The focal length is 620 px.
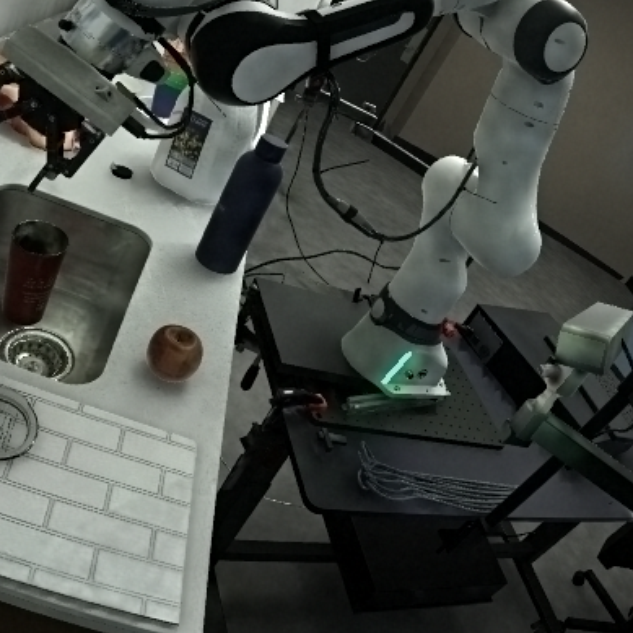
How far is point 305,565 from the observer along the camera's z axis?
65.69 inches

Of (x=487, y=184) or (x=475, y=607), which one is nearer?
(x=487, y=184)

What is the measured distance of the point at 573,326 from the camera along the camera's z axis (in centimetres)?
39.7

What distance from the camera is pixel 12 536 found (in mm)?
457

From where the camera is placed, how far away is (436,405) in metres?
1.176

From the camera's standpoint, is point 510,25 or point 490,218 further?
point 490,218

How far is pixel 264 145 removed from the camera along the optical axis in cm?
85.0

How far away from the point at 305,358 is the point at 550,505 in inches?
22.60

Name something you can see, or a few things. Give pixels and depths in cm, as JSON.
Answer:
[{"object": "apple", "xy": [166, 347], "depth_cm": 67.6}, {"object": "tumbler", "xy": [20, 295], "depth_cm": 83.3}, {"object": "white brick-pattern mat", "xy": [101, 497], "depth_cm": 53.5}, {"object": "dark blue water bottle", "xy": [253, 174], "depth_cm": 85.7}]

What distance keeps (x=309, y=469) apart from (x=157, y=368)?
0.318m

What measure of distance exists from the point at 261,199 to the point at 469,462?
0.610m

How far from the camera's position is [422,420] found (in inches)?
43.81

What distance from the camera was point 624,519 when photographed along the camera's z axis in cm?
123.1

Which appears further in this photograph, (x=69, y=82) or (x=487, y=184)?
(x=487, y=184)

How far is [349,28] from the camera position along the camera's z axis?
54.8 centimetres

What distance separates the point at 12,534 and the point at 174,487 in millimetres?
175

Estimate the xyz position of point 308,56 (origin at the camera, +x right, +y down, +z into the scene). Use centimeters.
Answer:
(-0.8, -24.4, 54.7)

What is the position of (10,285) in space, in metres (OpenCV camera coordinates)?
(-0.444, -0.053, 0.829)
